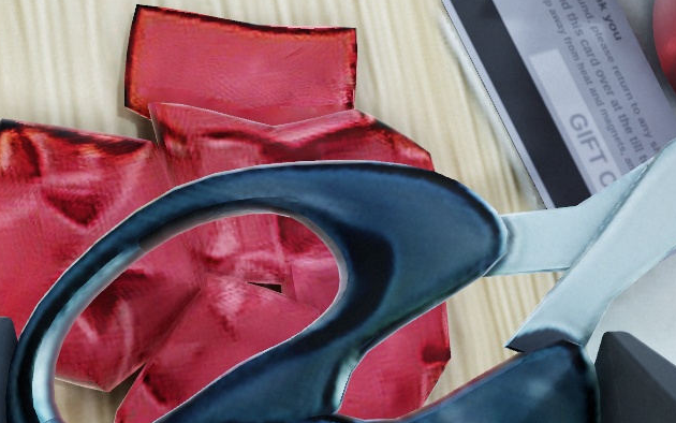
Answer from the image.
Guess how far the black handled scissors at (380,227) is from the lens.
about 11.1 centimeters
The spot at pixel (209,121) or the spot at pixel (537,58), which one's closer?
the spot at pixel (209,121)
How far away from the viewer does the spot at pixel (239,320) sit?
about 19.3 centimeters
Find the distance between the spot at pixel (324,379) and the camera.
about 10.7 centimeters
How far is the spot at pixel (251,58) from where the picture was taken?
about 21.7 centimeters
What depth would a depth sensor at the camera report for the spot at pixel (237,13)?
about 22.4 centimeters
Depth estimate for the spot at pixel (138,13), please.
about 21.8 centimeters
